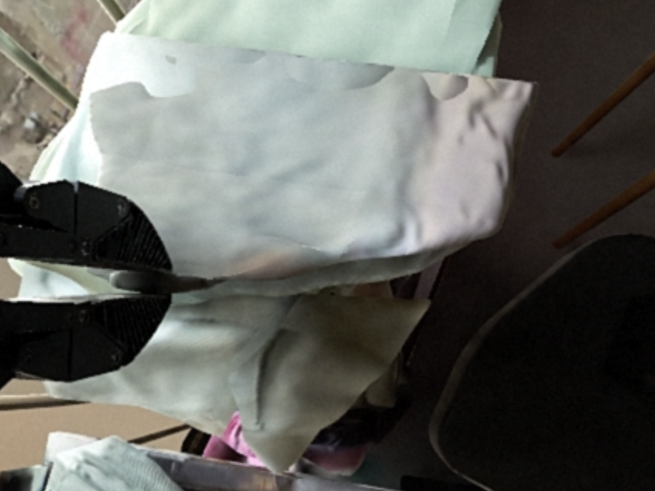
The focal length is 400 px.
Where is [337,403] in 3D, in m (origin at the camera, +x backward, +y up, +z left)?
(-0.257, -0.107, -0.005)

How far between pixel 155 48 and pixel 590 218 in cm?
98.3

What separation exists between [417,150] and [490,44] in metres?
0.120

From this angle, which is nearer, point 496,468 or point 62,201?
point 62,201

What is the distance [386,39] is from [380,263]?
163 mm

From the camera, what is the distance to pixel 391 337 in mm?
253

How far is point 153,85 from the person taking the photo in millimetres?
284

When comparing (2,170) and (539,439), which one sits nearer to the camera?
(2,170)

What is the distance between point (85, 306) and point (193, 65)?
0.220 metres

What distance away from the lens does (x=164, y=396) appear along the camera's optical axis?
10.91 inches

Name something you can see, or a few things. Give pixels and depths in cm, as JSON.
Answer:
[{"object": "garment", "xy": [351, 351], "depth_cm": 24.4}]

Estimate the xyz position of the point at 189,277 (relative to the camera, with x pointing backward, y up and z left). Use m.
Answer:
(-0.176, -0.015, 0.065)

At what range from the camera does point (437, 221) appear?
0.209m

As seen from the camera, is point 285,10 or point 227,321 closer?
point 227,321

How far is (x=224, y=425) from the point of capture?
32.9cm

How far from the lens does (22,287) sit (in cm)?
25.9

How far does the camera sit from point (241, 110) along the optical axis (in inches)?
10.38

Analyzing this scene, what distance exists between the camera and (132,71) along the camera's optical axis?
0.289m
